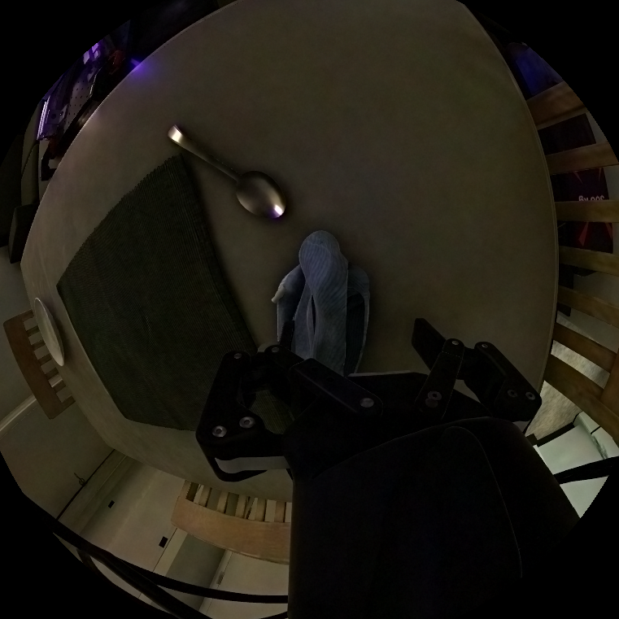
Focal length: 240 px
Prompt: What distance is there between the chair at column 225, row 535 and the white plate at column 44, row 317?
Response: 73.0 centimeters

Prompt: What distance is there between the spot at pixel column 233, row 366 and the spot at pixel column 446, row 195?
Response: 18.3 centimeters

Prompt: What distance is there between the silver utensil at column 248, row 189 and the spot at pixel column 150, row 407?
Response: 37.8 centimeters

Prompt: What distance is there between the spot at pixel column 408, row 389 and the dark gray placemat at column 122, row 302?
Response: 32.7 centimeters

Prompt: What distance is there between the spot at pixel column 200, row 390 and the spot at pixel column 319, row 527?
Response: 27.4 centimeters

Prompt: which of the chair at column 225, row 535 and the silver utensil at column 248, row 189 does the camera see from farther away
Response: The chair

